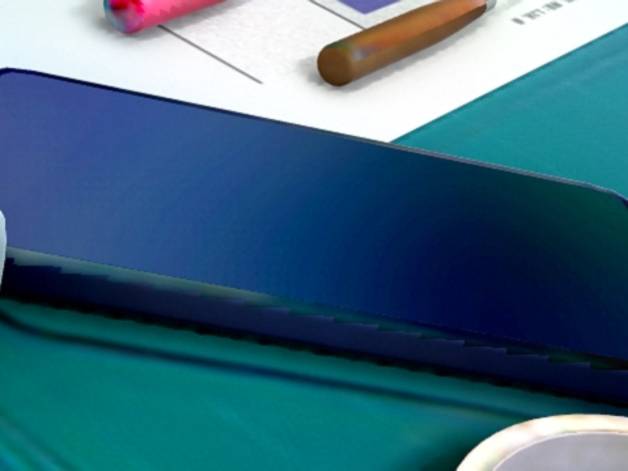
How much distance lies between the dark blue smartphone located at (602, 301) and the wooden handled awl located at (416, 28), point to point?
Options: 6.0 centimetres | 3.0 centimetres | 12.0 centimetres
12.0 centimetres
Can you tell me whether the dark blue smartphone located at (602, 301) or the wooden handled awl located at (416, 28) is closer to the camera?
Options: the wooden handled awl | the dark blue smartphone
the dark blue smartphone
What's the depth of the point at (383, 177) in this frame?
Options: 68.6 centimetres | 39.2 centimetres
39.2 centimetres
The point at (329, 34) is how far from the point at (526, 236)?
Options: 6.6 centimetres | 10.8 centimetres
10.8 centimetres
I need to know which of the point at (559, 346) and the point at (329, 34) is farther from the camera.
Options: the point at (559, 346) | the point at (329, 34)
the point at (329, 34)
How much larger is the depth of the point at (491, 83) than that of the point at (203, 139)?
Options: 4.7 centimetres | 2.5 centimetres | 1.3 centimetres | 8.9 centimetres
8.9 centimetres
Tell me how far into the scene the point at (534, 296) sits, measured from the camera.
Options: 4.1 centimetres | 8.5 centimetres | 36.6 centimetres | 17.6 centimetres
36.6 centimetres
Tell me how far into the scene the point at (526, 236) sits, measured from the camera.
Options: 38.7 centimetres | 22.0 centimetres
38.7 centimetres
